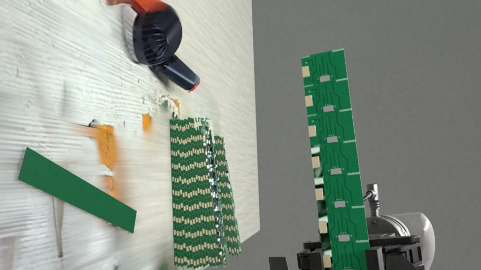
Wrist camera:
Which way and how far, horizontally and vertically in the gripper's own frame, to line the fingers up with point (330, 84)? 2.3 cm right; 8.2 cm up.
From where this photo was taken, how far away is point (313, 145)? Around 30.1 cm.
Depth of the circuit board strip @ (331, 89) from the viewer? Around 30.2 cm.
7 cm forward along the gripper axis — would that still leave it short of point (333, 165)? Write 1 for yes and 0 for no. 1
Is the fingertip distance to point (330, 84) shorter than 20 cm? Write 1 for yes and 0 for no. 1
